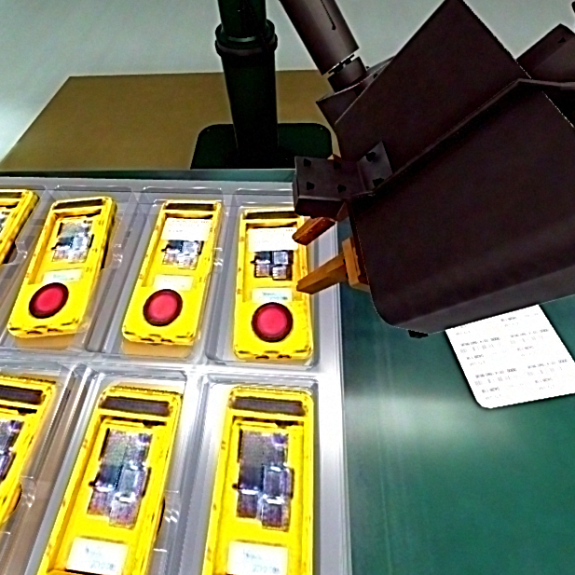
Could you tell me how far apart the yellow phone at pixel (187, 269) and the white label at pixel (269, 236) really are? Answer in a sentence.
I'd say 8.1 cm.
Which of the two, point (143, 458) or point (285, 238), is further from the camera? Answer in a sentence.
The farther one is point (285, 238).
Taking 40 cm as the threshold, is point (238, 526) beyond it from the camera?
Nope.
